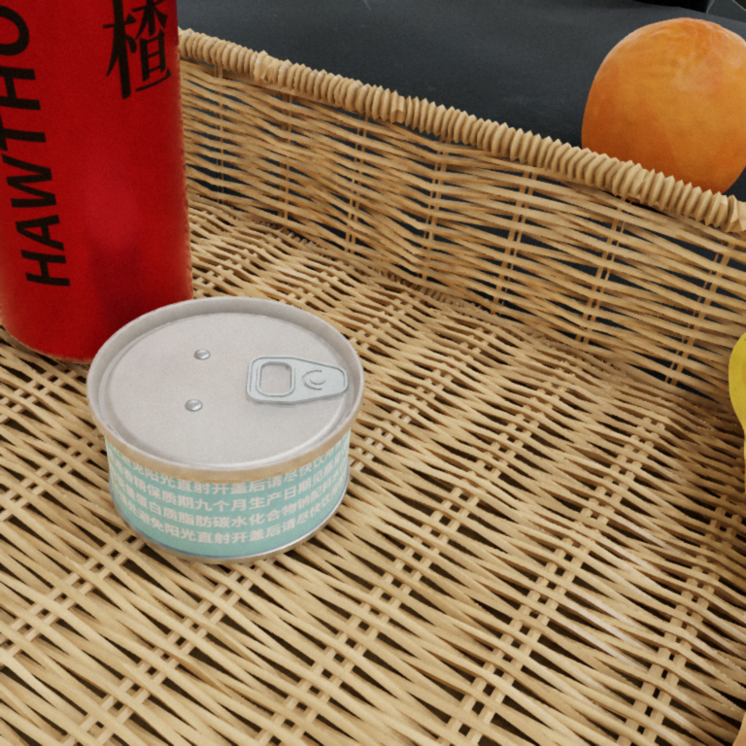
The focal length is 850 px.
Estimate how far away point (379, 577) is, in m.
0.193
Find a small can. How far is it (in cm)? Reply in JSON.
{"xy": [219, 450], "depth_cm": 17.5}
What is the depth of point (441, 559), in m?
0.195
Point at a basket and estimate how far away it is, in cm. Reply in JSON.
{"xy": [558, 619], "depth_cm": 18.6}
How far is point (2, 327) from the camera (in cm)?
25.5
